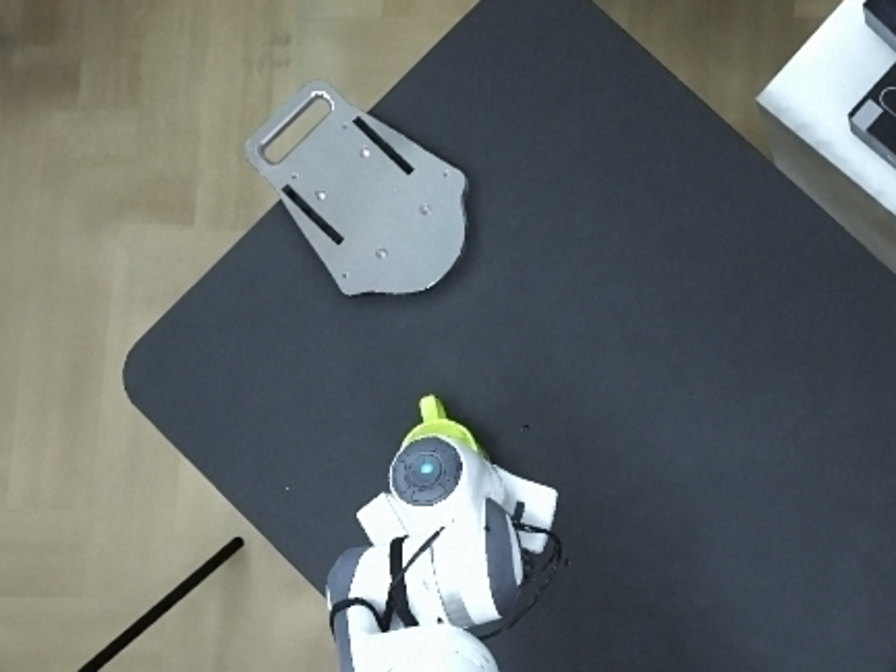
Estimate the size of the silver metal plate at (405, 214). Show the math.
Actual span ≈ 28.8 cm
Edge pixels: (284, 105), (446, 279)
Span in pixels = √((446 − 284)² + (279 − 105)²) = 238 px
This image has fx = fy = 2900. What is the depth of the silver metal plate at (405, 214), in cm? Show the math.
Distance = focal length × actual span ÷ span in pixels = 2900 × 28.8 ÷ 238 = 350.9 cm
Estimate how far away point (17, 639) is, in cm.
397.1
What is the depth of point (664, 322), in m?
3.272
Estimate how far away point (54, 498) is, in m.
4.027
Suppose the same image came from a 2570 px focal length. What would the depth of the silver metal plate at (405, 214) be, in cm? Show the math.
Distance = focal length × actual span ÷ span in pixels = 2570 × 28.8 ÷ 238 = 311.0 cm
